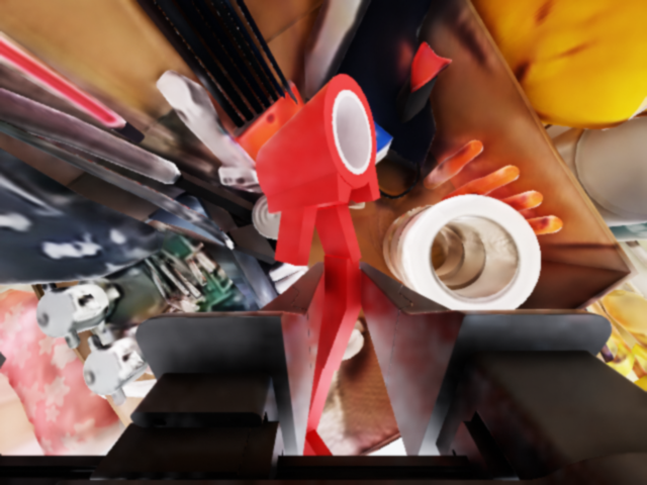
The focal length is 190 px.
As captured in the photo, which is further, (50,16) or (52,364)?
(52,364)

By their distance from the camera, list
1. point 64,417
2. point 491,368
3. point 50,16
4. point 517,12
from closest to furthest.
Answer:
point 491,368 < point 50,16 < point 517,12 < point 64,417

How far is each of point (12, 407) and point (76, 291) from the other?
0.315 ft

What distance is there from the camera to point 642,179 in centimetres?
10.1

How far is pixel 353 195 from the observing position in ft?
0.246

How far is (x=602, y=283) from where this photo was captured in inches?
4.08

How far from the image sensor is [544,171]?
0.365 ft

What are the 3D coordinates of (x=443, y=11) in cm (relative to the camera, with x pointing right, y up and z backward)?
(7.3, 14.1, -11.6)

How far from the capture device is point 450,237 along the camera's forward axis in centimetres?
17.2

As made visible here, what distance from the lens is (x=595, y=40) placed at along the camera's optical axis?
0.081 meters

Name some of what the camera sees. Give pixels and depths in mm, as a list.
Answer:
- grey pen (89,139): 88 mm
- red plastic bracket (290,173): 74 mm
- orange rounded rod (437,174): 159 mm
- white tape roll (507,292): 111 mm

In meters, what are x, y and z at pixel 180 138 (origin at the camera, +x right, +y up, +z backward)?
(-0.103, 0.075, -0.136)

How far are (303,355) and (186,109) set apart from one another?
0.462 feet

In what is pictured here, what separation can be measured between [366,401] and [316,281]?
0.111 metres

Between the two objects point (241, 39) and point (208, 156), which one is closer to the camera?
point (241, 39)

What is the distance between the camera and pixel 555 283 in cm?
12.0

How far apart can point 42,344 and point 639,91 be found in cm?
35.7

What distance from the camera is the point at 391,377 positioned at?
66 mm
